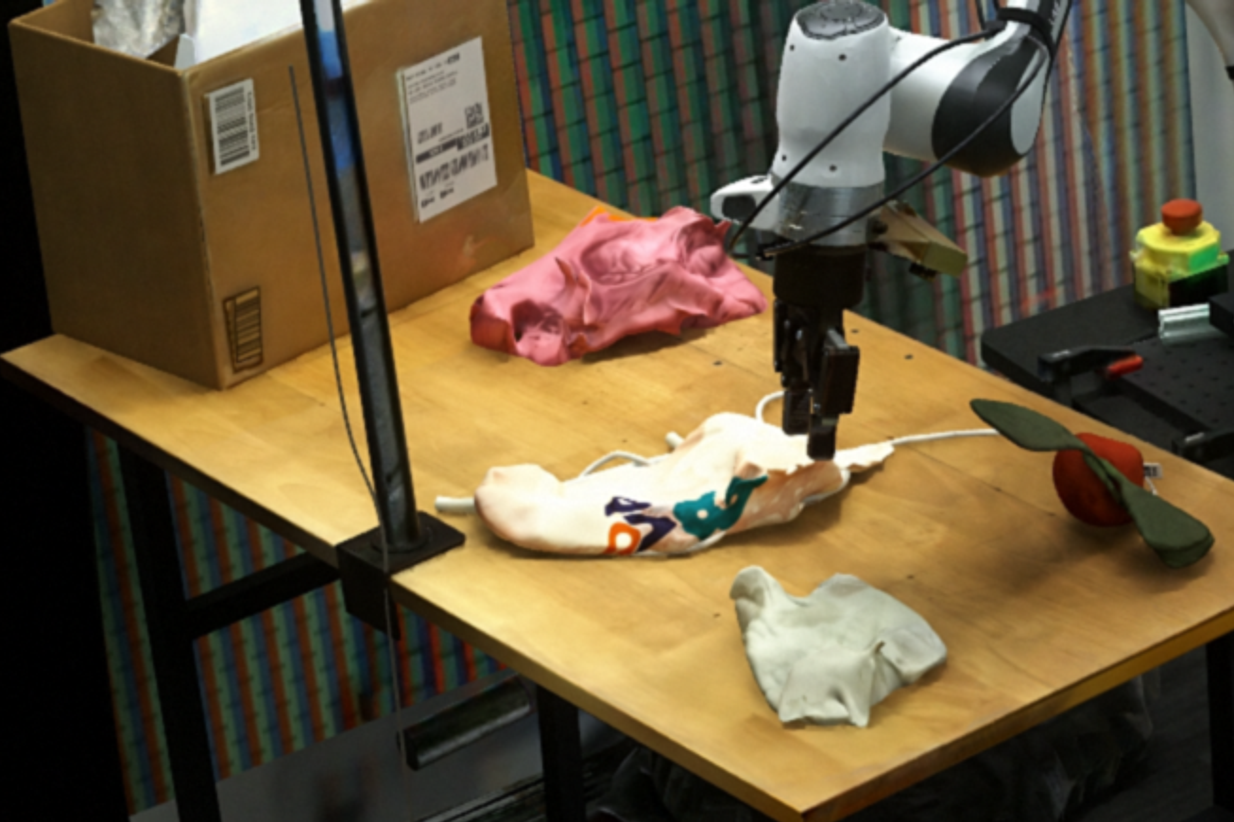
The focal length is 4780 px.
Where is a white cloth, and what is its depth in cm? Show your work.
Position in the image: (794, 669)
Edges: (743, 643), (946, 658)
Size in pixels = sqrt((946 - 743)**2 + (658 - 643)**2) = 204 px
Real size ~ 16.0 cm
Distance from the camera = focal length * real size / size in pixels = 4780 * 16.0 / 204 = 374.9 cm
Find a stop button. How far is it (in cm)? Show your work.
Position in the image: (1191, 252)
Edges: (1132, 267), (1220, 243)
Size in pixels = sqrt((1220 - 1132)**2 + (267 - 243)**2) = 91 px
Real size ~ 9.1 cm
Distance from the camera = focal length * real size / size in pixels = 4780 * 9.1 / 91 = 478.0 cm
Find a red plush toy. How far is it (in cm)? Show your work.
Position in the image: (1093, 486)
Edges: (975, 413), (1214, 540)
Size in pixels = sqrt((1214 - 975)**2 + (540 - 413)**2) = 271 px
Real size ~ 21.8 cm
Distance from the camera = focal length * real size / size in pixels = 4780 * 21.8 / 271 = 384.5 cm
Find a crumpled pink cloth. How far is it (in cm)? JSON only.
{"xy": [679, 259], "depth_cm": 434.6}
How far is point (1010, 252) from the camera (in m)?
5.49
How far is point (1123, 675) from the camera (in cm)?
374.2
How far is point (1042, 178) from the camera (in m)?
5.48
